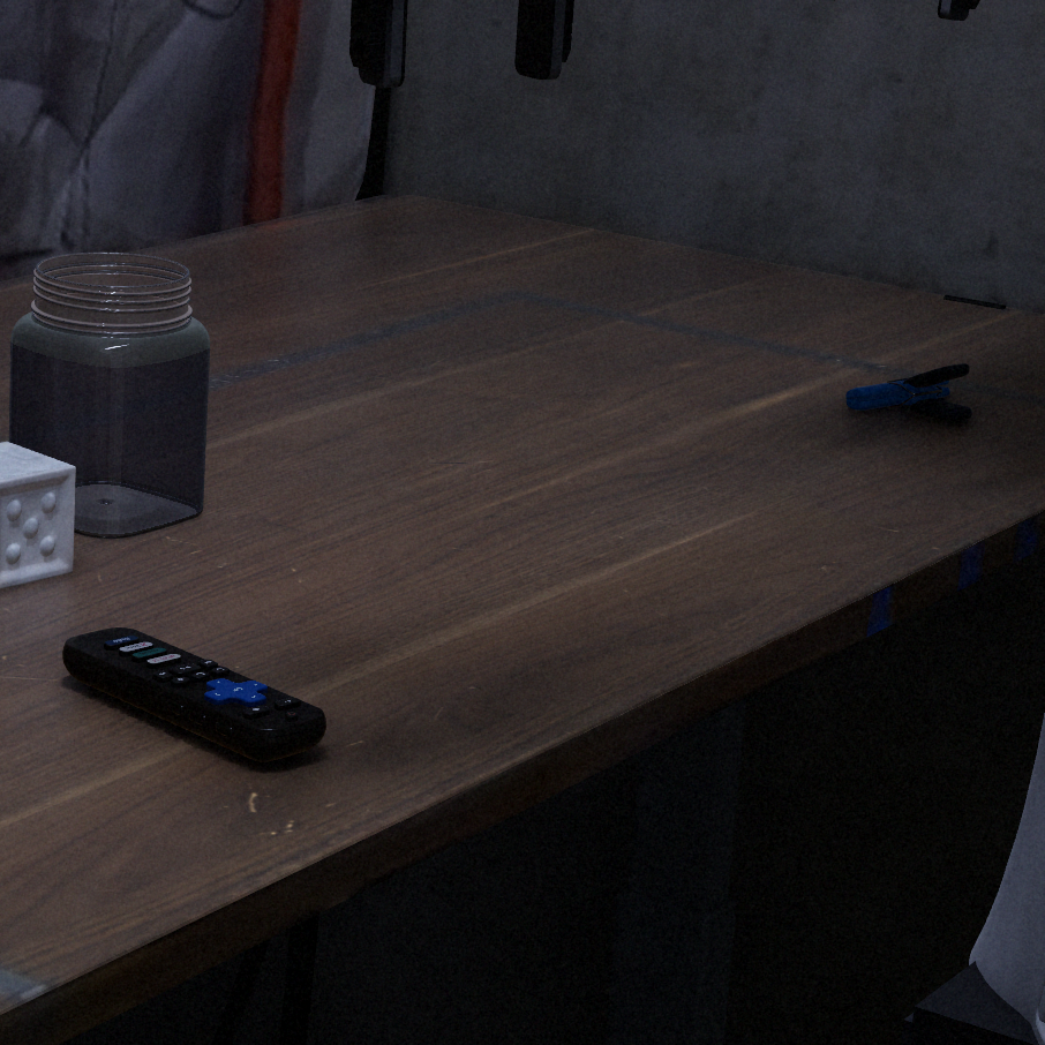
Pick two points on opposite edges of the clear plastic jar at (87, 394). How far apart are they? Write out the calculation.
Real size: about 10.0 cm
Opposite edges: (9, 393), (207, 397)
Size in pixels = sqrt((207 - 9)^2 + (397 - 393)^2) = 198 px
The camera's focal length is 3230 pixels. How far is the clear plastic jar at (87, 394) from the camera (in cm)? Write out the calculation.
Depth = focal length * real size / size in pixels = 3230 * 10.0 / 198 = 163.1 cm
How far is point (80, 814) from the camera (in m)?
1.28
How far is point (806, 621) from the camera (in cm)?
155.8
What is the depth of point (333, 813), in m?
1.30
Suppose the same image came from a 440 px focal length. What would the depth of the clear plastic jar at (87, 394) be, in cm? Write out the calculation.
Depth = focal length * real size / size in pixels = 440 * 10.0 / 198 = 22.2 cm
